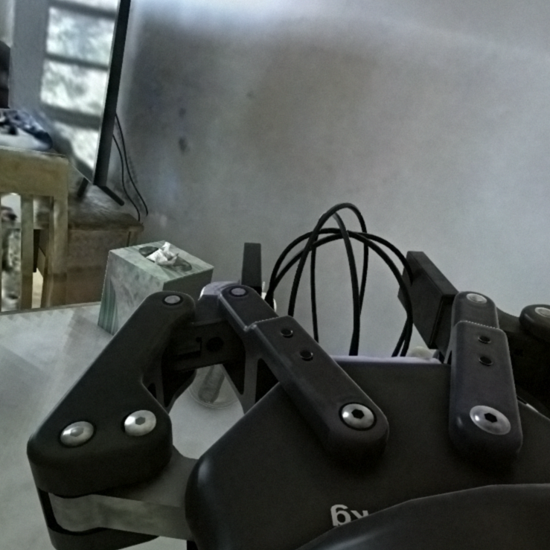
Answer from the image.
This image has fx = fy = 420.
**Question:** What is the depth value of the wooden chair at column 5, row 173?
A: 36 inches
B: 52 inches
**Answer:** A

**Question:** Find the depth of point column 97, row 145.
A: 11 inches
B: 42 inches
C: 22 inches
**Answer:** B

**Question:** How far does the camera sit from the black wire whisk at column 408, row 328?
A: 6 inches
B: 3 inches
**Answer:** A

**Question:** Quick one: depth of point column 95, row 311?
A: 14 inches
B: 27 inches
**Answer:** B

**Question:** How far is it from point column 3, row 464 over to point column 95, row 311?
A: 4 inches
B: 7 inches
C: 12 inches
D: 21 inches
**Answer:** C

